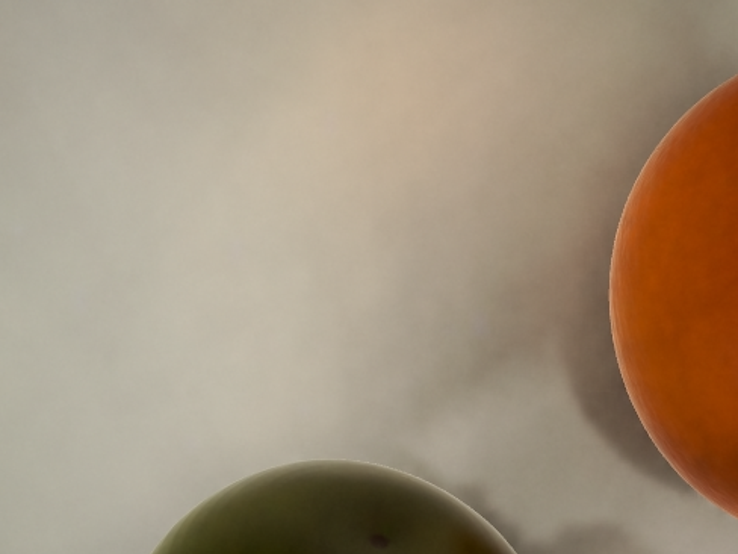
### From this vantage point, how far off is point (678,109)? Spell it out.
two hundred eight millimetres

### From this vantage point, how far off is point (118,460)? Spell it out.
two hundred eleven millimetres

### From this vantage point, how far off is point (716,368)? Spell it out.
one hundred fifty-two millimetres

### From this vantage point, how far off is point (635,454)? Spell it out.
two hundred thirteen millimetres

### From this vantage point, how far off is point (395,435)? Spell it out.
two hundred twelve millimetres

### From this vantage point, how far off is point (383,485)? Spell it out.
one hundred fifty-four millimetres

### Could you estimate how far point (268,547) is from the camera? Spell it out.
one hundred forty millimetres

